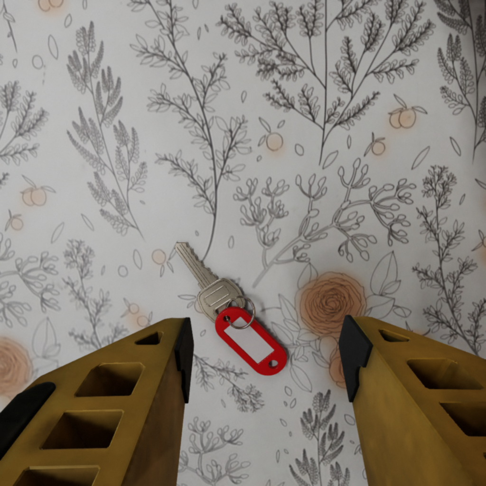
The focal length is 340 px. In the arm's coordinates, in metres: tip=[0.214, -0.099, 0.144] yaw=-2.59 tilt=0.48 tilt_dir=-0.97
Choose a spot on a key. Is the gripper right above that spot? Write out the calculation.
Key: pixel (242, 322)
Spot straight below the gripper: (259, 254)
Offset right in the picture: about -0.010 m
Offset up in the picture: about -0.039 m
Picture right, in the arm's axes = (cos(yaw), sin(yaw)) = (cos(-2.59), sin(-2.59)) = (-0.852, -0.524)
Picture up, in the arm's axes = (-sin(yaw), cos(yaw)) = (0.524, -0.852)
Move = offset right * picture right + offset up * picture up = -0.010 * (-0.852, -0.524) + (-0.039) * (0.524, -0.852) = (-0.012, 0.038) m
New position = tip + move = (0.214, -0.099) + (-0.012, 0.038) = (0.202, -0.061) m
Length of the move = sqrt((-0.012)^2 + 0.038^2) = 0.040 m
Lined up (within 0.02 m)? 0.040 >= 0.02, so no
